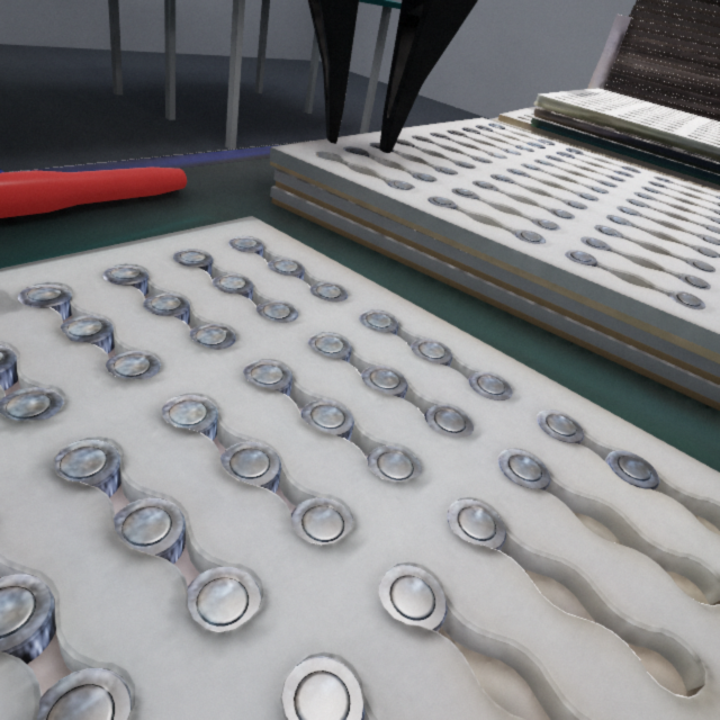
**Would you say the spot at pixel (629, 360) is behind the silvery-grey round disc near (405, 464), depth-wise, from the camera's view?**
yes

**How much depth separates the spot at pixel (435, 432) from the spot at pixel (708, 70), in inches? Number only.**
19.9

**Compute the depth difference, the spot at pixel (641, 163) minus the spot at pixel (449, 690). (Unit: inches) Number only.**
16.0

**Any idea how far the silvery-grey round disc near (405, 464) is from the spot at pixel (708, 70), in inches? Number only.**
29.0

**Give the depth of the blue-grey round disc near (104, 468) relative to the camera. (Unit: inches) Number only.**
4.0

